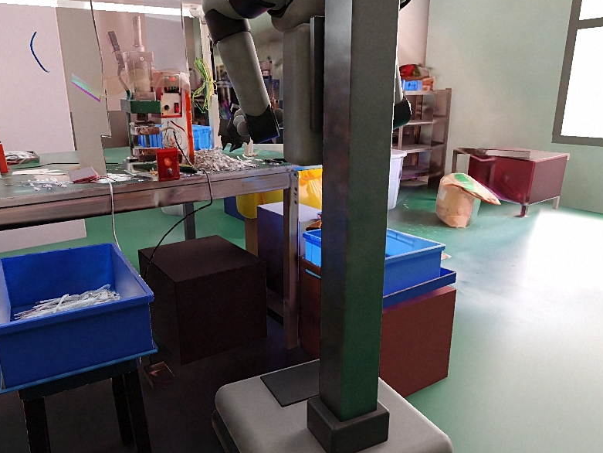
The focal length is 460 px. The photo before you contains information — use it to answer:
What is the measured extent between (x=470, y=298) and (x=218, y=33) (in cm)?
188.8

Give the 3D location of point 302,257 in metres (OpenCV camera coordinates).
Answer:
(0.001, 0.118, 1.757)

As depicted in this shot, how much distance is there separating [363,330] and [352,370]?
0.314 ft

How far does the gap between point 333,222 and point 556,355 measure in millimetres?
1384

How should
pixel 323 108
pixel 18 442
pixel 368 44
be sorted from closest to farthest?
pixel 368 44
pixel 323 108
pixel 18 442

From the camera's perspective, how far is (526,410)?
154.6 centimetres

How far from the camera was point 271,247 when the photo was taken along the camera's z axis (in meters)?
2.02

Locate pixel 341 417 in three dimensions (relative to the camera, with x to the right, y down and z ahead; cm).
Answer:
(8.9, 42.8, 104.8)

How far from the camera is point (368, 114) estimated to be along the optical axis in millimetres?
882

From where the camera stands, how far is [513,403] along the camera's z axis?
1574 mm

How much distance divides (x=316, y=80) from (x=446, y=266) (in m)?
2.08

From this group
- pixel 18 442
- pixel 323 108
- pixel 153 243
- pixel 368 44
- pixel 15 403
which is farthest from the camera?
pixel 153 243

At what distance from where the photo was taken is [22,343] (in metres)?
0.82

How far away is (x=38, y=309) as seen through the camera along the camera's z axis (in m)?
1.07

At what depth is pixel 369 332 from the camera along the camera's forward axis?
102.2 centimetres

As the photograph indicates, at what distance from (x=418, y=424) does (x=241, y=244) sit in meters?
2.14

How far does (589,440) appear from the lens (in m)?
1.42

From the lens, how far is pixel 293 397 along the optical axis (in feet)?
4.12

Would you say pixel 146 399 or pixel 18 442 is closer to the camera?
pixel 18 442

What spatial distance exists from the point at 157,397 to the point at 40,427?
25.87 inches

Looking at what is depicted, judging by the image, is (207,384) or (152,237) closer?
(207,384)

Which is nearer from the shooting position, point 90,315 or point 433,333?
point 90,315

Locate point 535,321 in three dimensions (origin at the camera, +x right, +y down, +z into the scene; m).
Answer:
(1.030, 0.422, 2.131)
